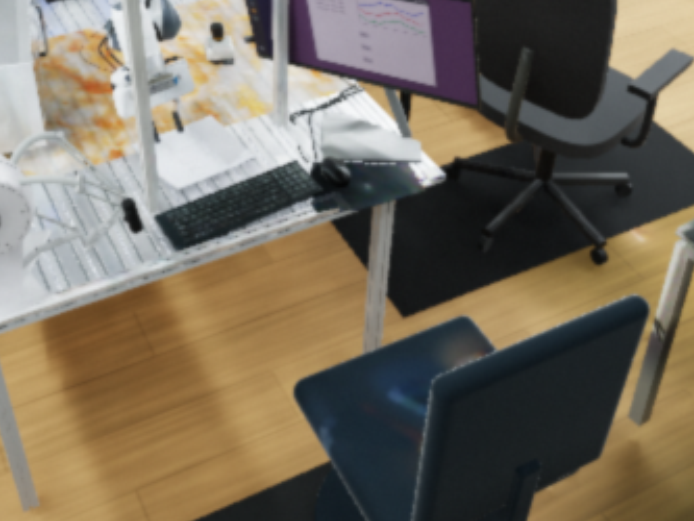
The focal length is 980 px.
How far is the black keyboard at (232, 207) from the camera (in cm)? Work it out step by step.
Real size ≈ 37.1 cm
Endpoints: (164, 235), (310, 176)
Size in pixels = sqrt((310 - 164)^2 + (235 - 176)^2) = 157 px
Depth = focal length * real size / size in pixels = 980 * 37.1 / 157 = 231.6 cm
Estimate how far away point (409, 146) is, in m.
2.42
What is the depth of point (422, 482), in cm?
170.9
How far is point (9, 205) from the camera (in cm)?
180.7
